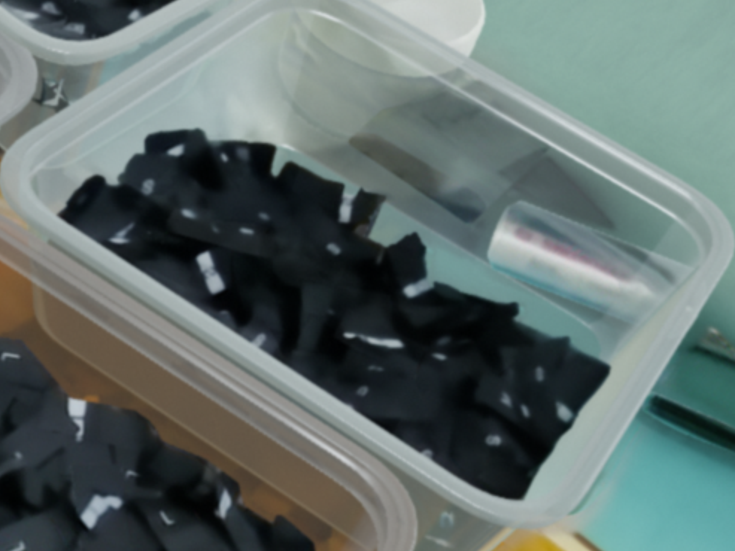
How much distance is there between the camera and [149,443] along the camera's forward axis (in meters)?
0.346

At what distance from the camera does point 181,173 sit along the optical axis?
16.02 inches

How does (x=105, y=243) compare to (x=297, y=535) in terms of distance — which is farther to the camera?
(x=105, y=243)

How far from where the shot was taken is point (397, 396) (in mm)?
363

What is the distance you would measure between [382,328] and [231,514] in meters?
0.074

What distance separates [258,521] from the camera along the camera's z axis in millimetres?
344

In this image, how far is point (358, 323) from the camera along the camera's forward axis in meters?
0.382

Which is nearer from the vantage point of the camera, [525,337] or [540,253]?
[525,337]

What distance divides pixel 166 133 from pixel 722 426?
0.198 metres

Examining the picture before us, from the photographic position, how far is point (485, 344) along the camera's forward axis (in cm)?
39.6

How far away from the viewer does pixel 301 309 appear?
0.375 m

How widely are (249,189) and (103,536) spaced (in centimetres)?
13.2

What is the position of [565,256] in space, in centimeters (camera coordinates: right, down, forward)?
(6.5, -0.6, 44.3)

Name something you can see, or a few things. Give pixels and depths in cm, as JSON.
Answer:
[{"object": "loose label", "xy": [105, 514], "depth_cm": 33.0}]

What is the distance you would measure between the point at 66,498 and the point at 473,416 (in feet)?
0.375

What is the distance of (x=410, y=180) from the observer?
448mm

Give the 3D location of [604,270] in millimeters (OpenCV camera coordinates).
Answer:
(78, -2, 444)

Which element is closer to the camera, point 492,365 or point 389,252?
point 492,365
